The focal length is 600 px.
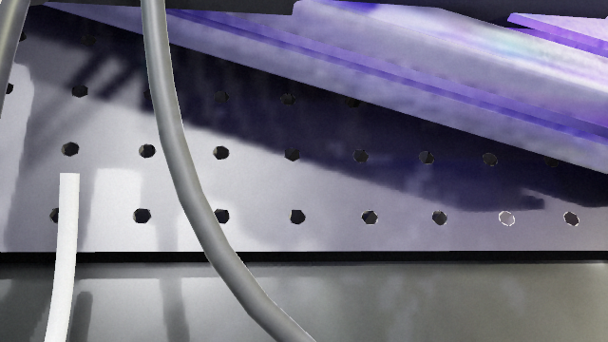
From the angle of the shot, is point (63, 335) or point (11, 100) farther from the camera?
point (11, 100)

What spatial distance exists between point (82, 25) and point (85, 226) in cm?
8.9

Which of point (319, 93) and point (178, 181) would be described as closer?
point (178, 181)

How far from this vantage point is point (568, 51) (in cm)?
20.0

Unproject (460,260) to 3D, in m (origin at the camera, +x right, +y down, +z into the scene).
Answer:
(0.055, 0.032, 0.212)

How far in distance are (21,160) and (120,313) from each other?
0.062m

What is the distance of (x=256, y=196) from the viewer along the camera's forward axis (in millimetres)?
204

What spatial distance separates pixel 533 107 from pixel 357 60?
6.7cm

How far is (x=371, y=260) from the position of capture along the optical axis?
20.6 cm

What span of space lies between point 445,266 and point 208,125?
0.098 meters

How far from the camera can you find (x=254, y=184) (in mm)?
207

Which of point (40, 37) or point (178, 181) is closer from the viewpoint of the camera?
point (178, 181)

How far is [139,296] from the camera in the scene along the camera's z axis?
0.617ft

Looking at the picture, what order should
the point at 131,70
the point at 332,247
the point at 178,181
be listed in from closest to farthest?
the point at 178,181, the point at 332,247, the point at 131,70

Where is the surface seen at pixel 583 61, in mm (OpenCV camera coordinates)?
(93, -36, 199)

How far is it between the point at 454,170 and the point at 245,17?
0.094 metres

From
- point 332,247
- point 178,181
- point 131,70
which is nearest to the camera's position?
point 178,181

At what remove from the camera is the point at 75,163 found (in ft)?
0.658

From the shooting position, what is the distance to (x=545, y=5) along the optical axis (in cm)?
20.5

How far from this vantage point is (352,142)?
223 mm

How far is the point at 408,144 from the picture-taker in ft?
0.742

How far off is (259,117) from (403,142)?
55 mm

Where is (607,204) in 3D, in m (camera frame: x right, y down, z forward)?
(0.114, 0.013, 0.225)
